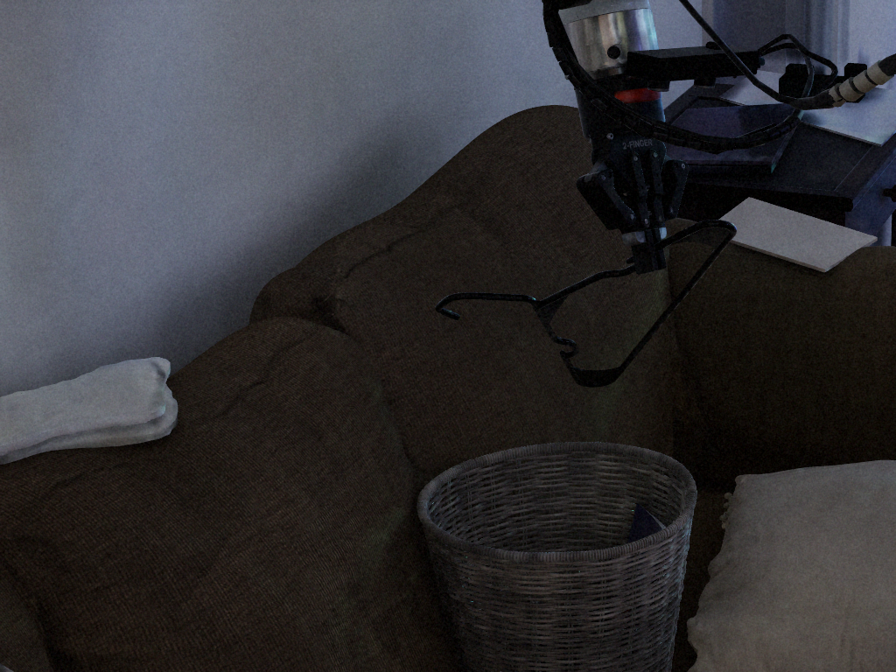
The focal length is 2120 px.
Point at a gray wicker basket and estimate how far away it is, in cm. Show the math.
Pixel: (549, 605)
Edges: (431, 556), (686, 556)
Span in pixels = 686 - 431 = 255 px
Real span ≈ 25.2 cm
Distance = focal length · real span / span in pixels = 2120 · 25.2 / 255 = 209.5 cm
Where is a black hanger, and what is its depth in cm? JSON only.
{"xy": [714, 228], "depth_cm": 186.3}
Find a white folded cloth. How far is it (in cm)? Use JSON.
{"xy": [120, 419], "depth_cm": 193.7}
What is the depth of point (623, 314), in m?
2.575
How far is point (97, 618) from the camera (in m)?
1.833
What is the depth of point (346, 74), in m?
2.682
